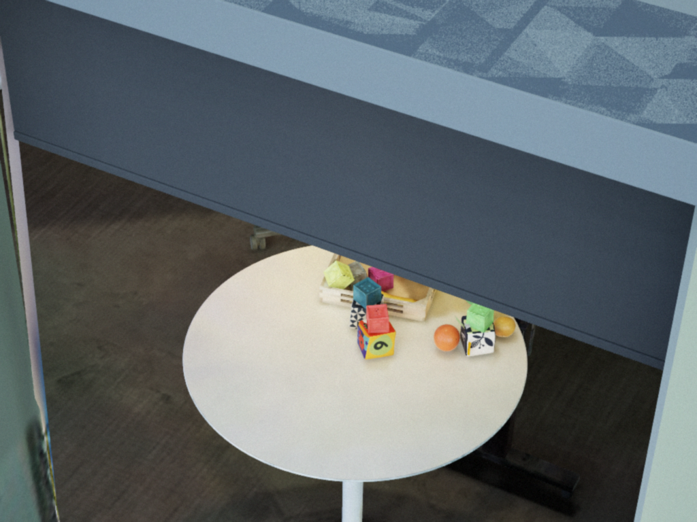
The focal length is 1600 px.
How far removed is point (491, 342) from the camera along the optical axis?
4.231 metres

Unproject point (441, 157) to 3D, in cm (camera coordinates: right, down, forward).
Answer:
(15.5, -17.3, 266.7)

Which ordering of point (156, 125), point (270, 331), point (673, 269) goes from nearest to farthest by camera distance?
point (673, 269), point (156, 125), point (270, 331)

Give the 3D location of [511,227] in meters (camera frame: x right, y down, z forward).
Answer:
(0.273, -0.056, 2.682)

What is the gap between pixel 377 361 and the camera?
13.885ft

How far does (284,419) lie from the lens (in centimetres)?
406.4

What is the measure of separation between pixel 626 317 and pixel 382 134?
0.510 metres

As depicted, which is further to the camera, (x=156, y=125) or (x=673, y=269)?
(x=156, y=125)

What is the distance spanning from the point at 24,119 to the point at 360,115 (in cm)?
78.0

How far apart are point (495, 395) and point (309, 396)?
48.0 cm

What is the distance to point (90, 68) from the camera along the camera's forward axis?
2954mm

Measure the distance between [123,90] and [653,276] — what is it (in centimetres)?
103.0

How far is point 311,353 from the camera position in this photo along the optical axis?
4.250 metres

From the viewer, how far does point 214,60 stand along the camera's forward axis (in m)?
2.790

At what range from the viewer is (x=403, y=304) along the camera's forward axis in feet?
14.210

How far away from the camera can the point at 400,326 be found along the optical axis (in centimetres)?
433.7

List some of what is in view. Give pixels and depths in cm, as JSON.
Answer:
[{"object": "yellow-green block", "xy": [333, 279], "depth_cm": 436.7}, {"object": "blue block", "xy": [368, 291], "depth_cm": 424.3}, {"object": "orange ball", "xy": [443, 337], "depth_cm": 421.8}, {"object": "picture cube", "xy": [371, 344], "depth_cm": 419.6}, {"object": "red block", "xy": [380, 312], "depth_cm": 417.6}]

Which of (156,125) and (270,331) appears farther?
(270,331)
